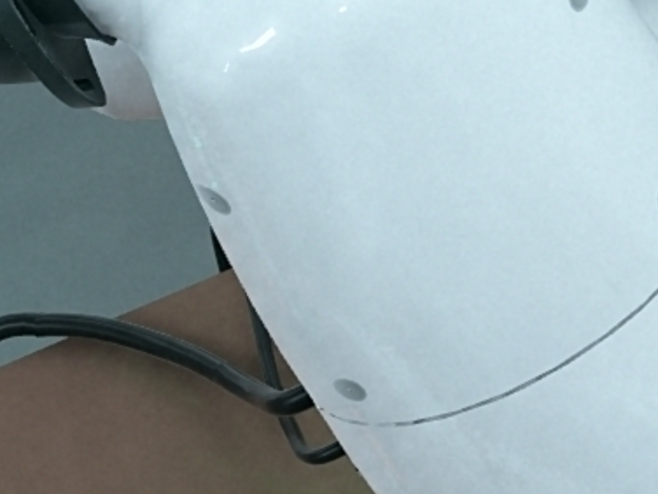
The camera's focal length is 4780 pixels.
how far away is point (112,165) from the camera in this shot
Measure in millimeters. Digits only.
3009
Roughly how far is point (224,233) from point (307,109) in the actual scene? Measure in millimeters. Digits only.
51
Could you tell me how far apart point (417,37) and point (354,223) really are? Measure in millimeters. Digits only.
43
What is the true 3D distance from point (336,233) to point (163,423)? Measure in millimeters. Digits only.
801
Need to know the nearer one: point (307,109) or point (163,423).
point (307,109)
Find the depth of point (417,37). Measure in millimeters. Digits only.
1004
